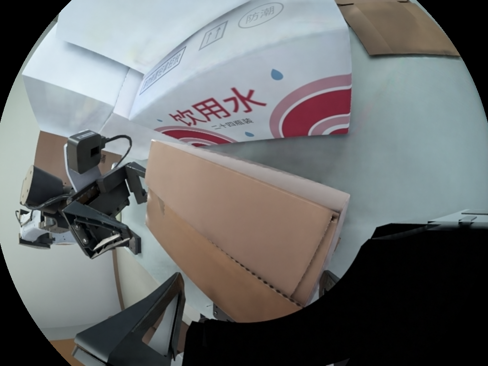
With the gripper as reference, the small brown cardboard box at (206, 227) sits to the left.
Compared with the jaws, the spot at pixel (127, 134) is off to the left.
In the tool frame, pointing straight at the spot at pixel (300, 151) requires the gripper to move up.
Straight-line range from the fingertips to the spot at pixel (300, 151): 222 millimeters.
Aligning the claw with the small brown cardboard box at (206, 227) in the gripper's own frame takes 33 millimeters left and 25 millimeters up.
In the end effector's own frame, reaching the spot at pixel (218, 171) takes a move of 22 millimeters left, 65 millimeters up and 38 millimeters forward.
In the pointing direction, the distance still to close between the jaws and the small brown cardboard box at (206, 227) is 31 millimeters.
